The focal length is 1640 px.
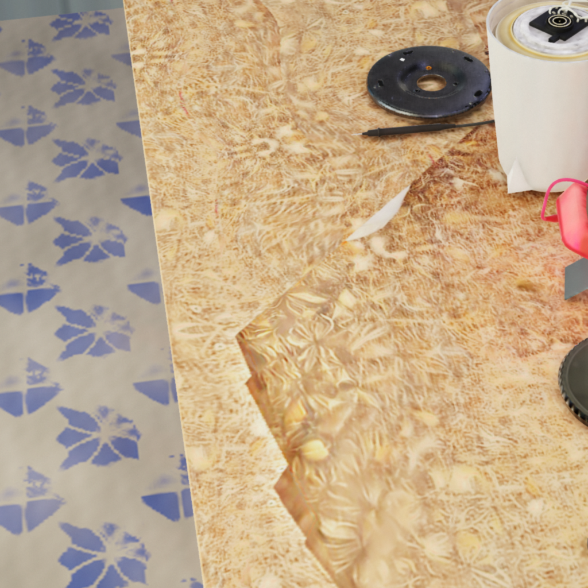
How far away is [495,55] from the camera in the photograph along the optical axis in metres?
1.841

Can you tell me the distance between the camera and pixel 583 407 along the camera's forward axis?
1.660m

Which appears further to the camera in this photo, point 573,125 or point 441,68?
point 441,68

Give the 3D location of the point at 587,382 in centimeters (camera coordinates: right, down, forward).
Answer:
(30.2, 9.1, 168.6)

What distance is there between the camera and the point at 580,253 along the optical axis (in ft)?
5.723

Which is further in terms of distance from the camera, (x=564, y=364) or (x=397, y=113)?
(x=397, y=113)

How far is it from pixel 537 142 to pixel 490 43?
0.415 feet

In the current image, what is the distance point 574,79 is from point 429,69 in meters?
0.362

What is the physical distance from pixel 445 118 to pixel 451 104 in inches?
0.93

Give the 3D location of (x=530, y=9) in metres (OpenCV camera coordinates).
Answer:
(0.273, -0.328, 1.887)

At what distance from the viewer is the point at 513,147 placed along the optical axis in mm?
1909

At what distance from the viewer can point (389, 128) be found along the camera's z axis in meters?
2.038

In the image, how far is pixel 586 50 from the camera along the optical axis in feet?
5.974

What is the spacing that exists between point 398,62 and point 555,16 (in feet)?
1.078

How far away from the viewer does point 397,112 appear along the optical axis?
2067 mm

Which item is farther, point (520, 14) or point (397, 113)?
point (397, 113)

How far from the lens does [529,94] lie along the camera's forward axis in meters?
1.833
